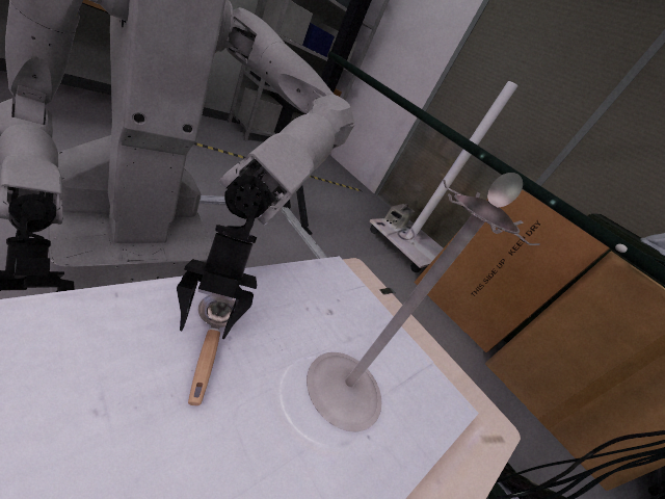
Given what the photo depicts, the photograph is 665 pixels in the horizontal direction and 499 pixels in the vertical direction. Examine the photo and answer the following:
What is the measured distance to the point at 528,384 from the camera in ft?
5.639

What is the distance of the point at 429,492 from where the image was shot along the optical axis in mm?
500

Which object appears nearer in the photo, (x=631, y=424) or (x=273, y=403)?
(x=273, y=403)

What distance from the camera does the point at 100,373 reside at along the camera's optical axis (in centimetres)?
41.5

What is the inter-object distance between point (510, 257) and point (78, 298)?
195.4cm

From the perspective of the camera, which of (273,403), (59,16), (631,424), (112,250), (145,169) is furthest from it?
(631,424)

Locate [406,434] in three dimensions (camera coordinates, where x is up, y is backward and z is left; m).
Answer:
(-0.319, -0.543, -0.129)

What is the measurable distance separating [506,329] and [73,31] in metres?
2.228

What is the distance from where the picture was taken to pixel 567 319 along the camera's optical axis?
1573mm

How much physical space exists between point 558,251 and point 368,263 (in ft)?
3.613

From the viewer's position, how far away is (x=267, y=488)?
39.5 centimetres

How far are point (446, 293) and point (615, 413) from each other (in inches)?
38.27

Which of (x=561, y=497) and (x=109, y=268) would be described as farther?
(x=561, y=497)

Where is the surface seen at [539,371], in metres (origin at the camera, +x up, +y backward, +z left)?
(-0.652, -1.675, -1.106)

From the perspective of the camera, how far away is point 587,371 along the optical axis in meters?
1.526

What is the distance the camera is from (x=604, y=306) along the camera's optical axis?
1.467 metres

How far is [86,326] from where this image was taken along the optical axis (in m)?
0.454
